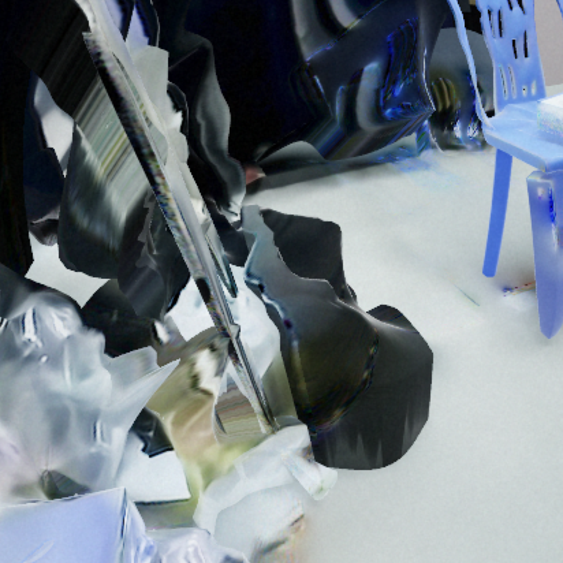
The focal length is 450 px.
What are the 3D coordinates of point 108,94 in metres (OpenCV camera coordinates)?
(-0.153, -0.170, 0.365)

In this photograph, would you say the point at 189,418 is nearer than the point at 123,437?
No

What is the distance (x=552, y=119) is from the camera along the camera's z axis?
2.343 ft

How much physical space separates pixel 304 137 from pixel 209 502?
1.38m

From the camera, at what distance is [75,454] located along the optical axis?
1.865 ft

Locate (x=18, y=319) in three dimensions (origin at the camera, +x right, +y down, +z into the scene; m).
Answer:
(-0.405, 0.062, 0.619)

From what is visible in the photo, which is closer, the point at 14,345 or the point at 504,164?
the point at 14,345

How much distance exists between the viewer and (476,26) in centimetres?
177.9

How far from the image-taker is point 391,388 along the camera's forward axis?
2.054ft

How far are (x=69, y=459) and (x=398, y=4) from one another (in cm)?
140.4

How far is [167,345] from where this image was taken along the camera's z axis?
62.1 cm

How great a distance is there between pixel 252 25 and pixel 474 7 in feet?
3.80

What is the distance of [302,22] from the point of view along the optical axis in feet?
4.48

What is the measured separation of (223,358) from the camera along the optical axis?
1.892ft

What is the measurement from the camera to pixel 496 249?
3.373 feet

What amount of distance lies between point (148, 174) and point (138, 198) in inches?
1.70

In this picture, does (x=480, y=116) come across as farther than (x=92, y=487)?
Yes
